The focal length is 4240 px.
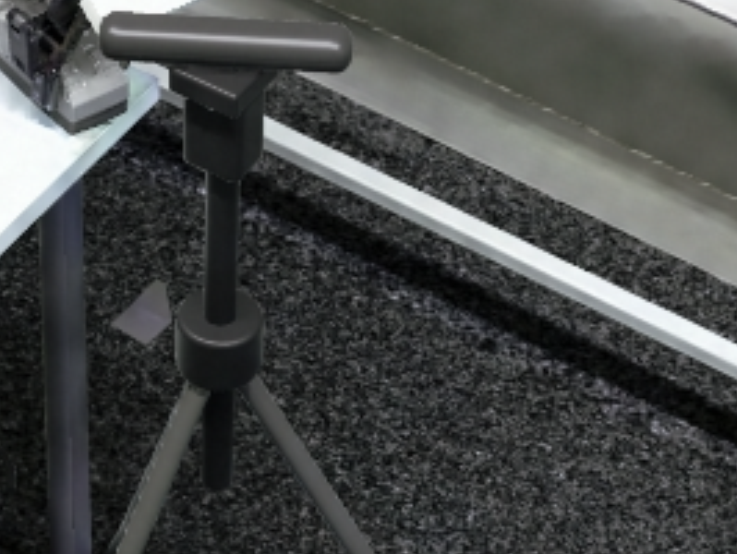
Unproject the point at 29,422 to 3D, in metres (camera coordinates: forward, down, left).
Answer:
(4.050, 0.139, 0.324)

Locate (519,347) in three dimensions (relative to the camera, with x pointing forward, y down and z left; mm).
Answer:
(4148, 69, -148)

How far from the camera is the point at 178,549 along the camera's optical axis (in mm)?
3939

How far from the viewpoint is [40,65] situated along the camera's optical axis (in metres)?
3.20

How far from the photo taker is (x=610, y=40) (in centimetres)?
413.1

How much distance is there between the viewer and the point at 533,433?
406.5 cm

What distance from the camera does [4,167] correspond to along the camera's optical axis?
3.24 meters

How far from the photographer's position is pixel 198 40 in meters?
2.87

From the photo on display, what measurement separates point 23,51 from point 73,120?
86 mm

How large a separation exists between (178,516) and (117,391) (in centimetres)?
17.3

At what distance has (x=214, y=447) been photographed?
3.15m

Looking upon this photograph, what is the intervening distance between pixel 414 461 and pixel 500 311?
0.22 meters

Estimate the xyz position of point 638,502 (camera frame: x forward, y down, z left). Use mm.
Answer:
(4005, 213, -255)

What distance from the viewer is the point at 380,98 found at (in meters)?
4.37

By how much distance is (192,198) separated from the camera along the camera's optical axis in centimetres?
428.4
